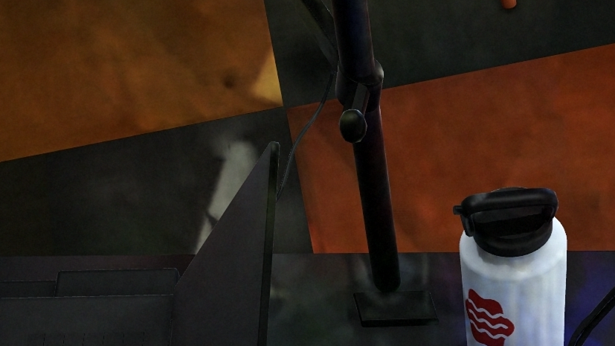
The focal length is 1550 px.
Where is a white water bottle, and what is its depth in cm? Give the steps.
Location: (495, 327)
Edge pixels: (464, 308), (565, 300)
Apparent size = √((565 − 464)² + (308 − 300)²) = 101 px
Real size ≈ 9.0 cm
Depth = focal length × real size ÷ apparent size = 1550 × 9.0 ÷ 101 = 138.1 cm
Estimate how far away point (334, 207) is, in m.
2.595
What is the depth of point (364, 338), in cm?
150.8
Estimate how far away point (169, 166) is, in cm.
267.1
